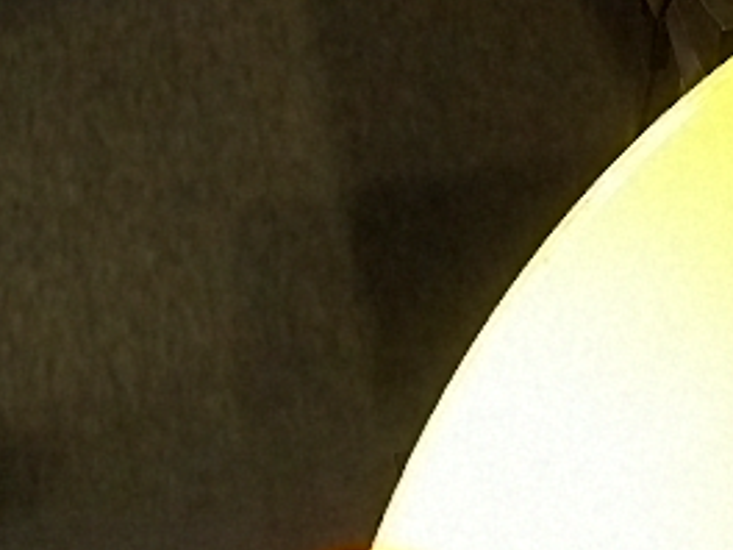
Relative to the camera, pixel (184, 251) sits at a depth of 1.8 meters.
Relative to the camera, pixel (206, 87) sits at a depth of 1.9 meters.
Looking through the camera, pixel (284, 498) is about 1.7 meters away.
From the lens, pixel (129, 312) is about 1.8 meters away.
The z-distance from the camera to pixel (565, 315) is 0.5 meters.
